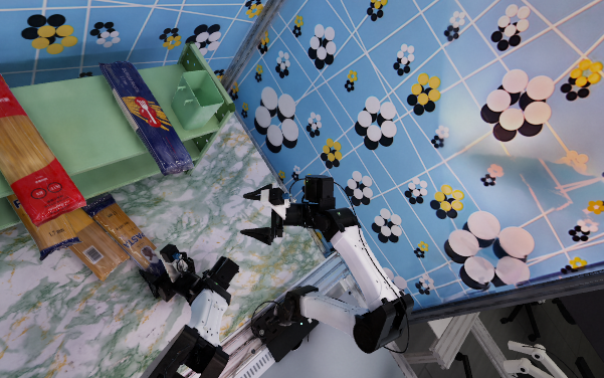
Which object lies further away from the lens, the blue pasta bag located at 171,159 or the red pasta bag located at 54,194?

The blue pasta bag.

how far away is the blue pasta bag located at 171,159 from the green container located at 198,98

About 18.9 centimeters.

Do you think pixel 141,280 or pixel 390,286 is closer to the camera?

Pixel 390,286.

